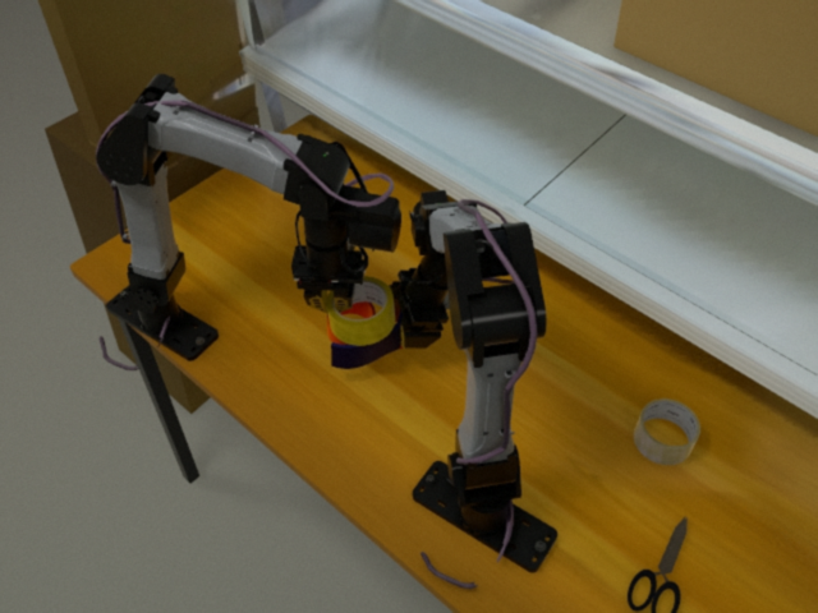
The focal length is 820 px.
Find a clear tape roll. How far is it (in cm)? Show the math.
Position in the image: (679, 454)
Edges: (651, 460), (681, 402)
Span in pixels = √((681 − 651)² + (460 − 402)²) = 65 px
Actual span ≈ 9.6 cm
Depth = focal length × actual span / span in pixels = 820 × 9.6 / 65 = 121.1 cm
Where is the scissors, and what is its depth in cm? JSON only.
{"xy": [671, 560], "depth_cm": 108.2}
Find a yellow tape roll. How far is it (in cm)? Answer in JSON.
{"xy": [372, 293], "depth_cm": 123.9}
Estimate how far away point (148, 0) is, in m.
1.440
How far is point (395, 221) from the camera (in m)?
1.055
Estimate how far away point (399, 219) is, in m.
1.080
